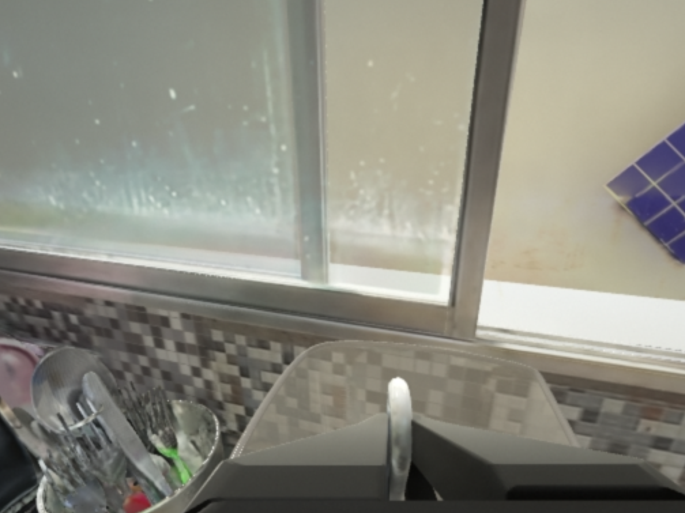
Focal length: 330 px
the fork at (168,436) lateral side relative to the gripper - left
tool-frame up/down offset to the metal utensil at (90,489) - down: 4.5 in
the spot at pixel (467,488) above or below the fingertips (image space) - below
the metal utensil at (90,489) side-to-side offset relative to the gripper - left: 8.4 in
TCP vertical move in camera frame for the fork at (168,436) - down
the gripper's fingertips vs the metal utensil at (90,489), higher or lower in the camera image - higher
